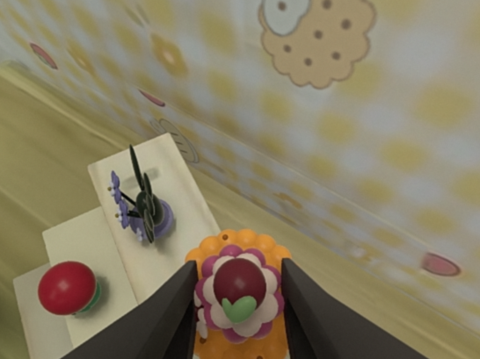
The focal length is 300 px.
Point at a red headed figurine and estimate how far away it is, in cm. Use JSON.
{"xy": [78, 293], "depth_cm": 19.4}
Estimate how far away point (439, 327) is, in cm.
32.9
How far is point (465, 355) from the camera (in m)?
0.318
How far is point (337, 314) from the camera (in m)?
0.069
